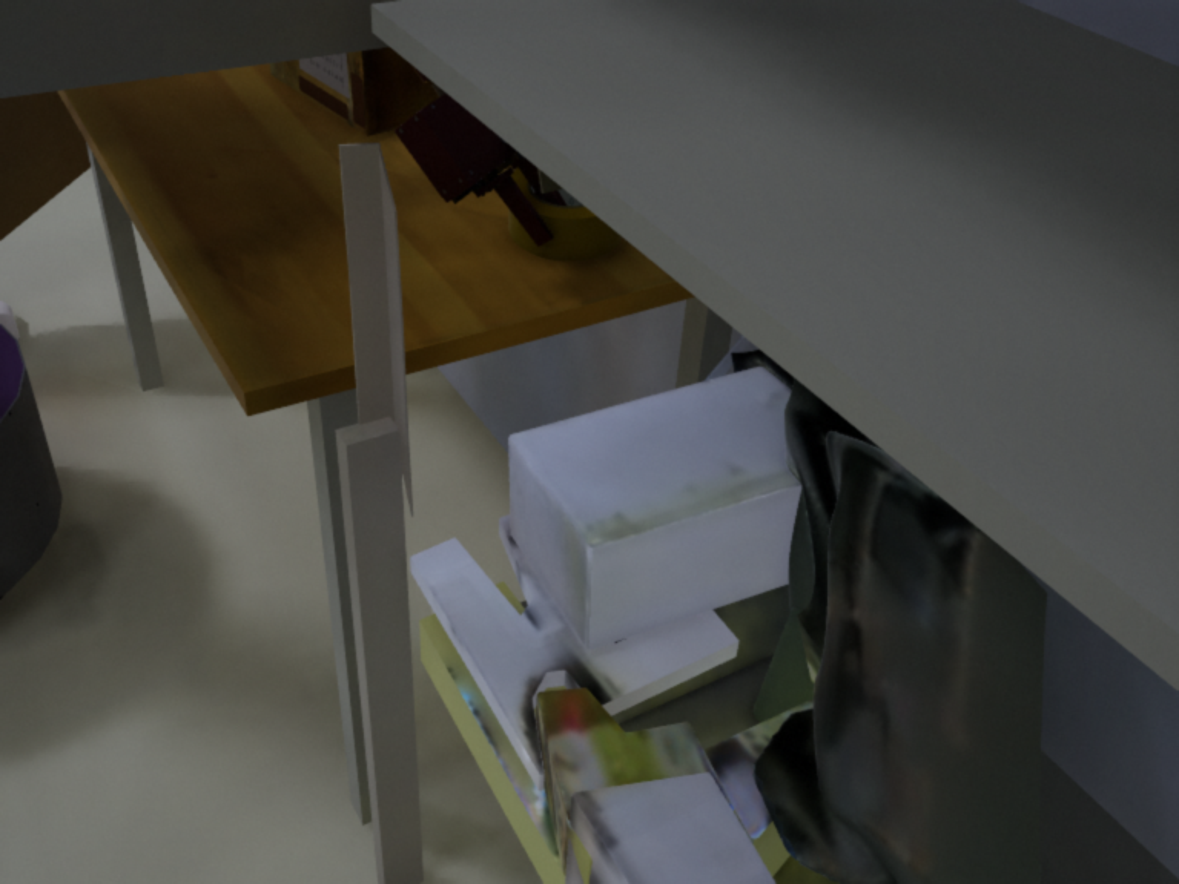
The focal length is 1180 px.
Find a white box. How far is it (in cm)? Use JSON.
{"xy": [610, 560], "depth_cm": 97.4}
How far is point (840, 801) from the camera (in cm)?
88.0
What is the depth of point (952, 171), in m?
0.67
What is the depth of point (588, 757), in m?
0.93
